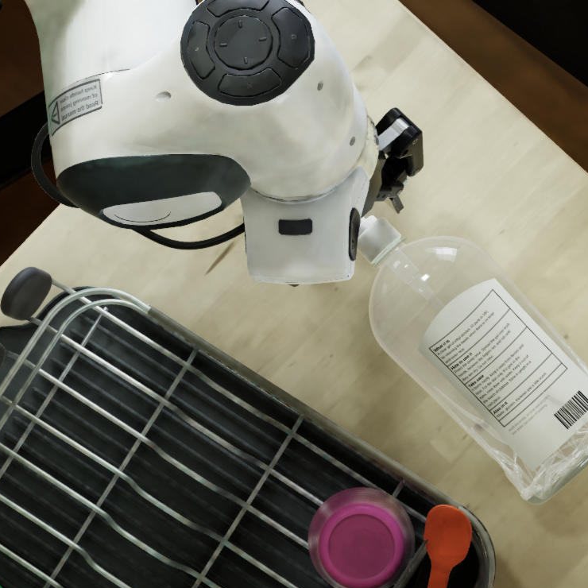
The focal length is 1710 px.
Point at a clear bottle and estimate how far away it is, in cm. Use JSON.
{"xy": [448, 333], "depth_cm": 120.7}
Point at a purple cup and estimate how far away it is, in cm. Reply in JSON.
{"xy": [367, 547], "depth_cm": 113.1}
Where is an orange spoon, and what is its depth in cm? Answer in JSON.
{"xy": [442, 528], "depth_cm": 110.4}
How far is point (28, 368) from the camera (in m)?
1.274
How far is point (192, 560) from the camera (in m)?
1.244
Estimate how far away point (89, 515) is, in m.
1.234
